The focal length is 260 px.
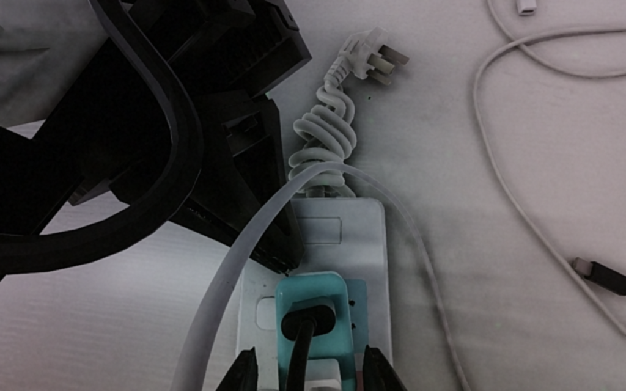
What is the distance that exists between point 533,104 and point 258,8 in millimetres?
195

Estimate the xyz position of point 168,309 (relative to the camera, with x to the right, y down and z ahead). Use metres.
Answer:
(-0.091, 0.071, 0.165)

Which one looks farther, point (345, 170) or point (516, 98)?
point (516, 98)

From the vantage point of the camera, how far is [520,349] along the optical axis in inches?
5.83

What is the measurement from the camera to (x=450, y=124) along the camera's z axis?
0.600 feet

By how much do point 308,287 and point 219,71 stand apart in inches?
3.63

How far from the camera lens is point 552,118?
179 millimetres

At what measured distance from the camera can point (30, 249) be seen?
0.031 m

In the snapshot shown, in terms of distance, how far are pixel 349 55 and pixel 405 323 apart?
171mm

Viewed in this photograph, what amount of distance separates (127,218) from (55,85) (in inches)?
2.75

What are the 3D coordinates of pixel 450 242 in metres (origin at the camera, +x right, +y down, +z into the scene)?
(0.086, 0.030, 0.164)

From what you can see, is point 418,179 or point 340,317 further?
point 418,179

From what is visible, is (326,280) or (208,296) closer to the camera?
(208,296)

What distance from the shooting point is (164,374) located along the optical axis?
0.156m

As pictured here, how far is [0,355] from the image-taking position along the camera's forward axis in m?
0.165

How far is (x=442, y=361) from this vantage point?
14.9 centimetres

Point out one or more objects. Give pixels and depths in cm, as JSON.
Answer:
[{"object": "white charging cable", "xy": [194, 372], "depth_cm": 2.7}, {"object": "black usb connector", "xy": [294, 314], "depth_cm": 7.3}]

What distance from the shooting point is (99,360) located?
160 mm
